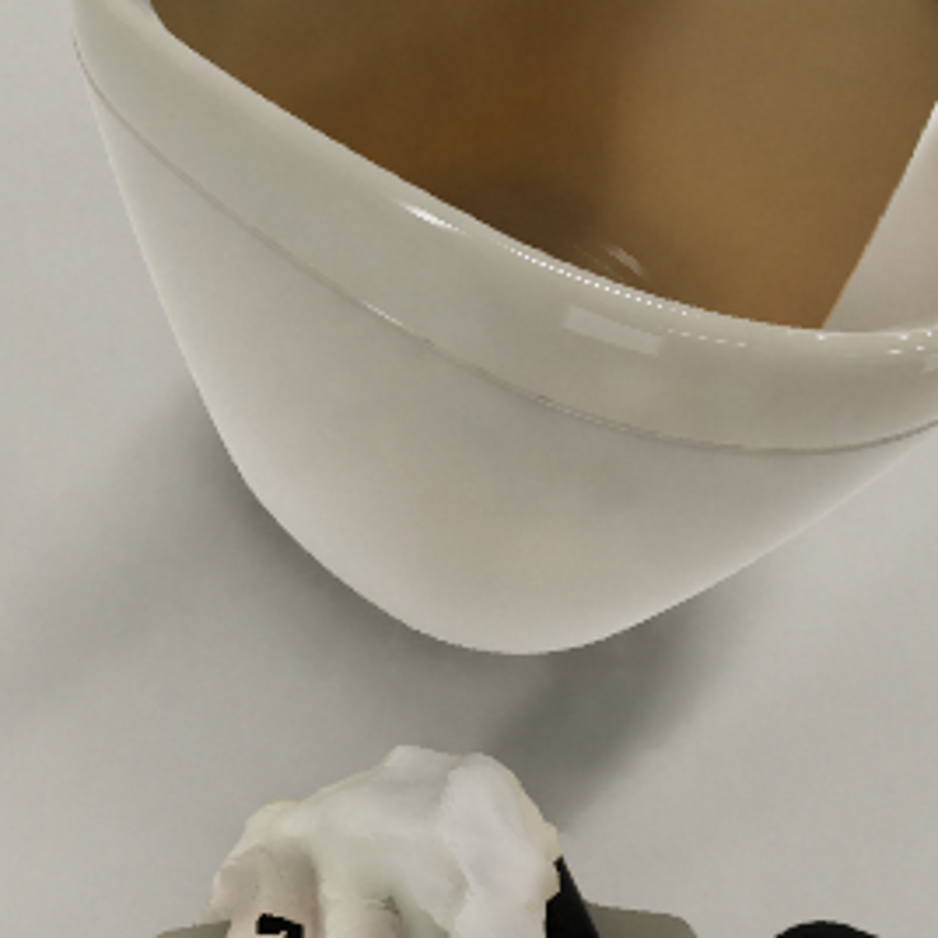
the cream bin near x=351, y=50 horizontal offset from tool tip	1 cm to the left
